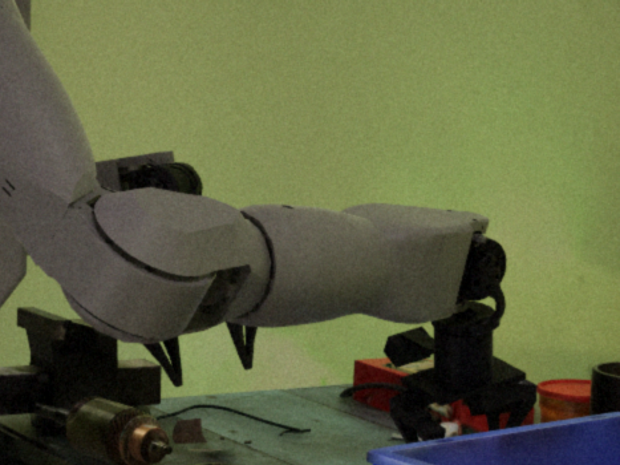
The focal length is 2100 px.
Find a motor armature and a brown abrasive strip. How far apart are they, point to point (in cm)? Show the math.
Motor armature: pixel (116, 421), depth ≈ 242.3 cm
Brown abrasive strip: pixel (194, 425), depth ≈ 262.1 cm
Gap across the image ≈ 9.1 cm
Depth gap = 262.1 - 242.3 = 19.8 cm
Distance = √(gap across the image² + depth gap²) = √(9.1² + 19.8²) = 21.8 cm
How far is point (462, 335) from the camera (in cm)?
200.5
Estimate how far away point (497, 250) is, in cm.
198.1
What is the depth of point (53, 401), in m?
2.588
